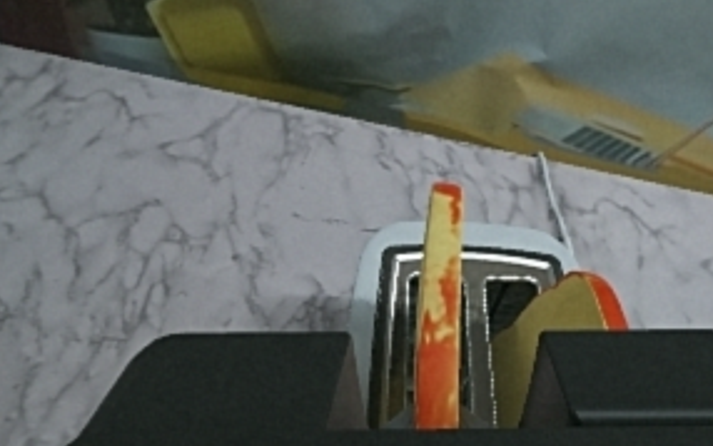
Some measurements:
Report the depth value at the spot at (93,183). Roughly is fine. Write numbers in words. Twenty-one inches.
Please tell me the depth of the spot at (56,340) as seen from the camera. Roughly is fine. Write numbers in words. Eighteen inches.
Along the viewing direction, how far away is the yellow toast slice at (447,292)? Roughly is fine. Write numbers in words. Five inches.
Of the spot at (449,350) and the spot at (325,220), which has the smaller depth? The spot at (449,350).
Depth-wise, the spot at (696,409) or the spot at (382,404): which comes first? The spot at (696,409).
